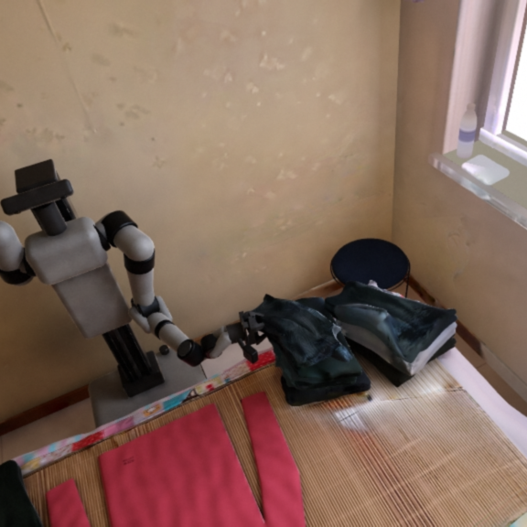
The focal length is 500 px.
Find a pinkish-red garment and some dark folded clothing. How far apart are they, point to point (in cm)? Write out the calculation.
Pinkish-red garment: at (155, 470), depth ≈ 144.3 cm
Dark folded clothing: at (422, 324), depth ≈ 150.8 cm
Offset across the image ≈ 89.6 cm
Depth offset = 150.8 − 144.3 = 6.5 cm
Total distance = √(offset across the image² + depth offset²) = √(89.6² + 6.5²) = 89.8 cm
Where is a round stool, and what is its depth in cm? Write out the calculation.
Pixel: (357, 256)
Edge pixels: (332, 258), (409, 271)
Size in pixels = √((409 − 332)² + (271 − 258)²) = 78 px
Real size ≈ 34.2 cm
Depth = focal length × real size ÷ size in pixels = 500 × 34.2 ÷ 78 = 219.2 cm
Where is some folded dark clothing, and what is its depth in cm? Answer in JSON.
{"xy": [324, 385], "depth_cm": 150.9}
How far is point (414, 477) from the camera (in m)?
1.35
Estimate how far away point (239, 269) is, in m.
2.27
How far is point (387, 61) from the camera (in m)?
1.96
